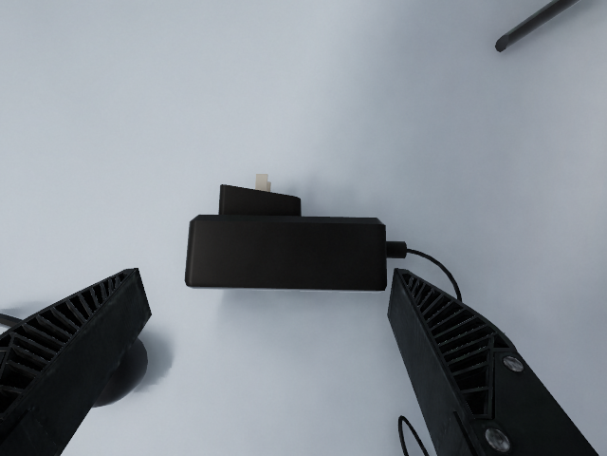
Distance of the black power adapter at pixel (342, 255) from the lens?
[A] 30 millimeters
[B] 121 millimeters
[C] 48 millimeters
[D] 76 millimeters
[B]

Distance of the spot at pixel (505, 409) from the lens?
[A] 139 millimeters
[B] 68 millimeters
[B]

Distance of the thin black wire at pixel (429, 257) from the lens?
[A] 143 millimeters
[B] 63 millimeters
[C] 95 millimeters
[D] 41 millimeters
[A]

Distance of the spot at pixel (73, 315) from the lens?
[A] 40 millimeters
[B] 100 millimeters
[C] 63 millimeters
[B]

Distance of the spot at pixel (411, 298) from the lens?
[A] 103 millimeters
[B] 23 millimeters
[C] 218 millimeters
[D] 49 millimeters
[A]

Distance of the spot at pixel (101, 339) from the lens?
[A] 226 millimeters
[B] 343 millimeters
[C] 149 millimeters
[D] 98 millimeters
[D]

